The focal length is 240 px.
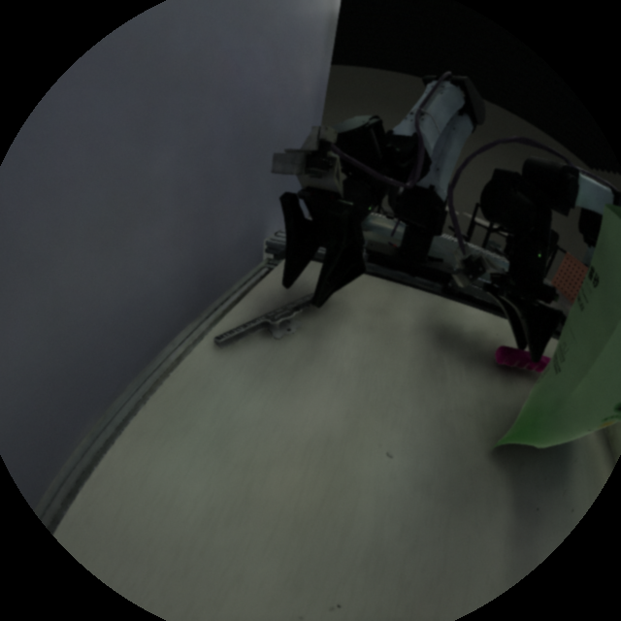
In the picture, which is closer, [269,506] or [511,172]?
[269,506]

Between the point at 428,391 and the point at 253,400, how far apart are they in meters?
0.17

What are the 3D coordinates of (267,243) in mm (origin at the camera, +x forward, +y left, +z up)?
(497, 95, 148)

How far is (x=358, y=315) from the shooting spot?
1.018ft

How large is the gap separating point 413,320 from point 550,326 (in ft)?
0.68

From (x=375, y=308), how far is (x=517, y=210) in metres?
0.23

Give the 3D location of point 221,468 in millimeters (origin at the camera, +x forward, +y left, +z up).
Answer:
(137, 65, -115)

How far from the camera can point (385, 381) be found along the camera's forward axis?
22.3cm

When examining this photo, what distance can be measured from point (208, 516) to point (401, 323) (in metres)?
0.30

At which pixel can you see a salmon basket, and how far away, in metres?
(557, 282), 0.655 metres

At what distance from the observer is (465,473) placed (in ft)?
0.46

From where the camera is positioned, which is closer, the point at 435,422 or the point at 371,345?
the point at 435,422

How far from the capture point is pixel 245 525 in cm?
10.5

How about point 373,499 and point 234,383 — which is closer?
point 373,499

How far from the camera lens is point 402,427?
18.1 centimetres

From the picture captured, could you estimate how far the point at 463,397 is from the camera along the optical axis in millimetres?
210

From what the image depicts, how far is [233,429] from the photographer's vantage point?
0.541 feet

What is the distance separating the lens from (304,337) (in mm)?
265
